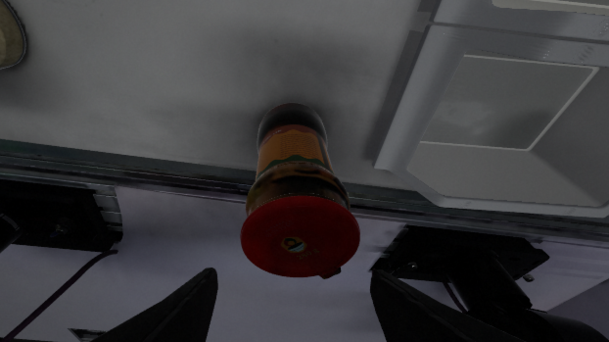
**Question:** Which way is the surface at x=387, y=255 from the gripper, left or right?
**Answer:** right

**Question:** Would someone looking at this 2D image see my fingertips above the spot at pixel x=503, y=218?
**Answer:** no

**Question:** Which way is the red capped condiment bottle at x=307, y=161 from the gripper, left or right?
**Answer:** right

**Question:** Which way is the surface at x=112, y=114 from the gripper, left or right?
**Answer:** left

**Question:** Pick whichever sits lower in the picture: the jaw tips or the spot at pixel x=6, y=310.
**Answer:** the spot at pixel x=6, y=310

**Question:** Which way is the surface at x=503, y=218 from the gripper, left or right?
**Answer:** right

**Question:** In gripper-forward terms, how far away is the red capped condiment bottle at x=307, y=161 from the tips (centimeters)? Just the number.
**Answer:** 5.5

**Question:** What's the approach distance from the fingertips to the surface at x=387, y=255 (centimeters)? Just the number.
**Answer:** 14.8

